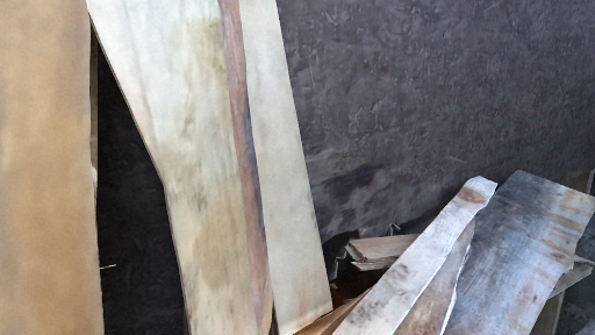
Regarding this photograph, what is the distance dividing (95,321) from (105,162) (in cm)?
11.4

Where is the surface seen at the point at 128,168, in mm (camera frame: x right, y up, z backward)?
(-120, 0, -258)

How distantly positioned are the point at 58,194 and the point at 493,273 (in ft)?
1.170

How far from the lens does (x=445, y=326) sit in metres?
0.287

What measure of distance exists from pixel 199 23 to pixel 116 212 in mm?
154

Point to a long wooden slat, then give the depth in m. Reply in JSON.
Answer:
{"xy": [425, 262], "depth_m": 0.342}

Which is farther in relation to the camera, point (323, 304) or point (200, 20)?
point (323, 304)

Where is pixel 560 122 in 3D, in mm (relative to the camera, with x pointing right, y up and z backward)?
(433, 74, -600)

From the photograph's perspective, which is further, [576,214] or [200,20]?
[576,214]

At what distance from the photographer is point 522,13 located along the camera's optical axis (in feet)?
1.519

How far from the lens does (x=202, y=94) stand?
0.184 m

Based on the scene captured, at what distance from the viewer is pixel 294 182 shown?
274 mm

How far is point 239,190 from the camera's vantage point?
0.205 meters

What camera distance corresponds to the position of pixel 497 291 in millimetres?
328

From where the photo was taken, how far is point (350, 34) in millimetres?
330

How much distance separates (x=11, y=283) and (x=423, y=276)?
29.4 centimetres

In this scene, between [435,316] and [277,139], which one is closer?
[277,139]

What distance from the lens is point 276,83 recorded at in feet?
0.840
